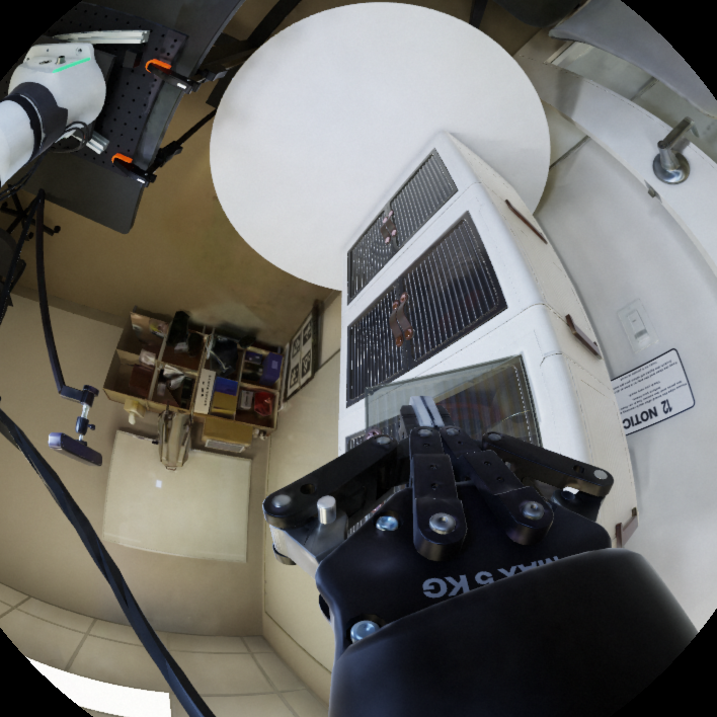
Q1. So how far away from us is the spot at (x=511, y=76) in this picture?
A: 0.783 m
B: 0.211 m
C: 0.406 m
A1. C

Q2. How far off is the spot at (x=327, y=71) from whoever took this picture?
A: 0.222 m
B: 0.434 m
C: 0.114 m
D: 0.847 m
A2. B

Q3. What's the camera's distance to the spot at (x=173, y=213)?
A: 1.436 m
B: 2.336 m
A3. A

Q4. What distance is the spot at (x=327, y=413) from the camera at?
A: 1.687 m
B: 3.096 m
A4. A

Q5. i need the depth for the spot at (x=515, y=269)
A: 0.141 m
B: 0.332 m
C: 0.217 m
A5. B

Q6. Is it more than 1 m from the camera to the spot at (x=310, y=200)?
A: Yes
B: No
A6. B

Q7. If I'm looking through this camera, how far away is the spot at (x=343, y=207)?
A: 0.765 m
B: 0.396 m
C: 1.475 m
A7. A

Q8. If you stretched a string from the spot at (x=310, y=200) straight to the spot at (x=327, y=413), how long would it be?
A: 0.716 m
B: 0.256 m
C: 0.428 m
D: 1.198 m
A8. D

